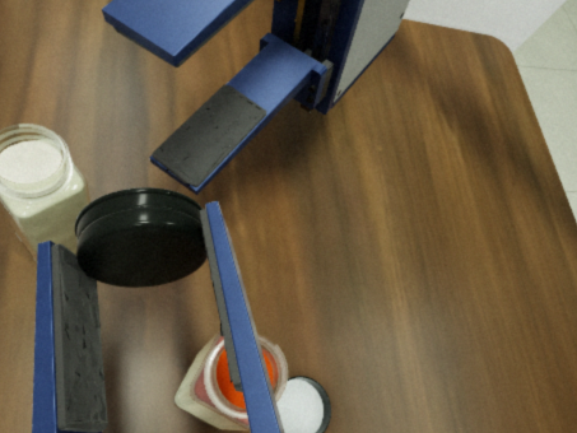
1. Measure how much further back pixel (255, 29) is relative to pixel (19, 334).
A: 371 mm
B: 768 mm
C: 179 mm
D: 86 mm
C
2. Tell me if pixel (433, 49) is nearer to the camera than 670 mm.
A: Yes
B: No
A
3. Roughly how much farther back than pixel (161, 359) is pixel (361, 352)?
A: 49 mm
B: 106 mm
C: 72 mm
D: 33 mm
A
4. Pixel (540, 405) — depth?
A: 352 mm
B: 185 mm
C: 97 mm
A
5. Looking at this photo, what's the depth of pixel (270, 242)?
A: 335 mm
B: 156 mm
A
